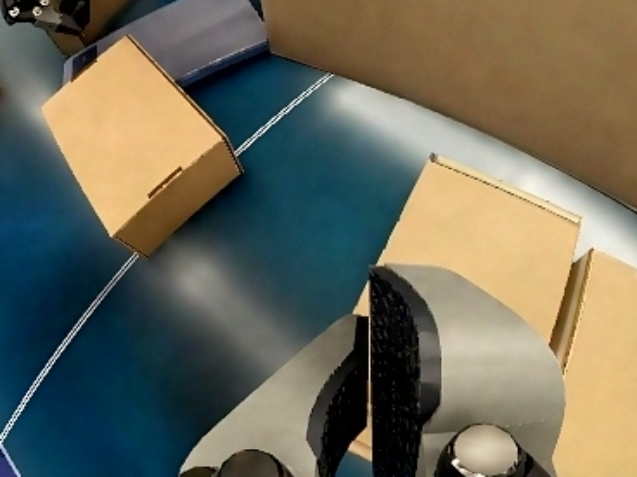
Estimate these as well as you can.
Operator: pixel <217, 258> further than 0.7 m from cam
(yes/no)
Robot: no
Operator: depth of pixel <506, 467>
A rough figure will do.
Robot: 0.03 m, roughly.
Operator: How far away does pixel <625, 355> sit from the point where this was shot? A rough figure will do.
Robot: Around 0.19 m.
